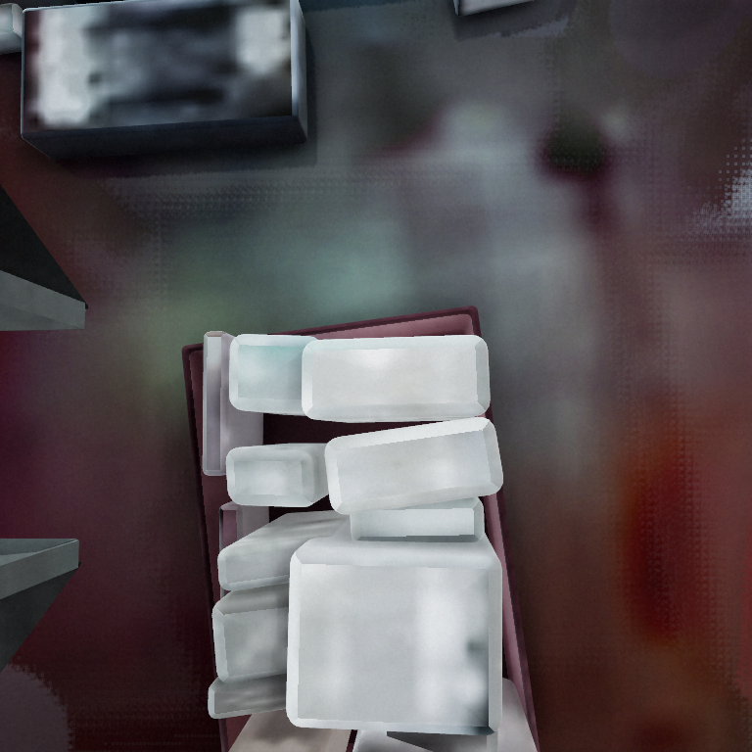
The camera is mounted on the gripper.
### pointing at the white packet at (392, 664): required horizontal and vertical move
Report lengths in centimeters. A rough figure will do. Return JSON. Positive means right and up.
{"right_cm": 8, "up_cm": -5}

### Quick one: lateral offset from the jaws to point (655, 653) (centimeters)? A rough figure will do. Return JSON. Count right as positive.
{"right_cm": 17}

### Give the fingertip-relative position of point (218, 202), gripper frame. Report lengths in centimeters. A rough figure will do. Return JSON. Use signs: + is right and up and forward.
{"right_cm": 1, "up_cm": 9, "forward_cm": 10}

